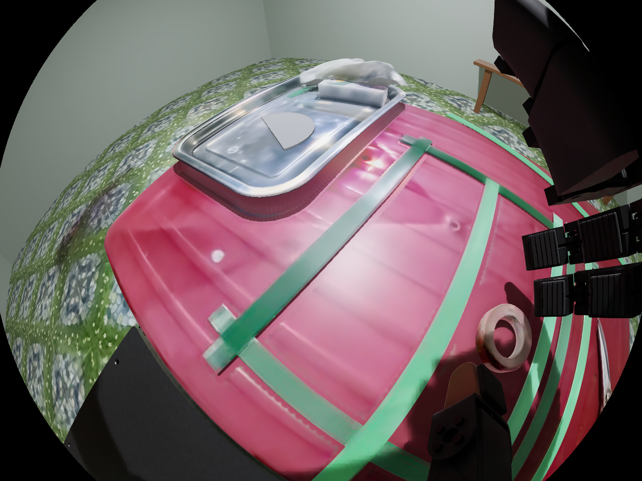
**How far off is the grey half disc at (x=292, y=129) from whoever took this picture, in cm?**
23.7 centimetres

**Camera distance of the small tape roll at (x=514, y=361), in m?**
0.088 metres

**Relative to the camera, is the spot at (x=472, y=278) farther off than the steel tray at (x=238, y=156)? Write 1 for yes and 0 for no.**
0

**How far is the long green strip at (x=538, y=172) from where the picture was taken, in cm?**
19.5 centimetres

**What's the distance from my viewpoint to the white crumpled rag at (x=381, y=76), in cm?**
24.8 centimetres

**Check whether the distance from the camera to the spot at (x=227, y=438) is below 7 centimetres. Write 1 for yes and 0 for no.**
0

